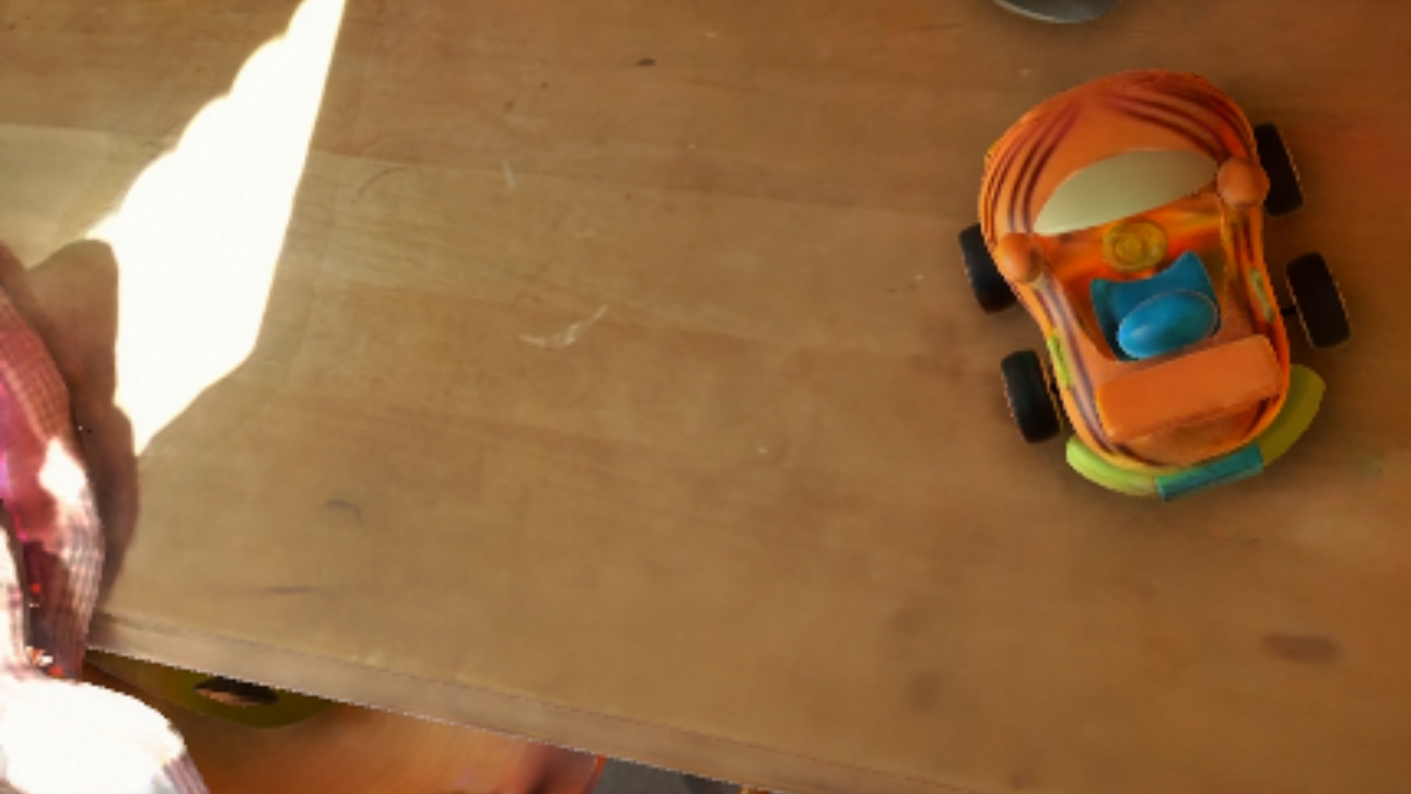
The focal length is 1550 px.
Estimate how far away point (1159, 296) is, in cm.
41.2
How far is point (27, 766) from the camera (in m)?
0.56
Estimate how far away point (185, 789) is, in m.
0.55
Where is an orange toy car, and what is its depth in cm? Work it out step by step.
Location: (1143, 349)
Endpoints: (1086, 82), (1220, 485)
Apparent size = √((1220 - 1086)² + (485 - 82)²) = 425 px
Real size ≈ 12.0 cm
Distance = focal length · real size / apparent size = 1550 · 12.0 / 425 = 43.8 cm
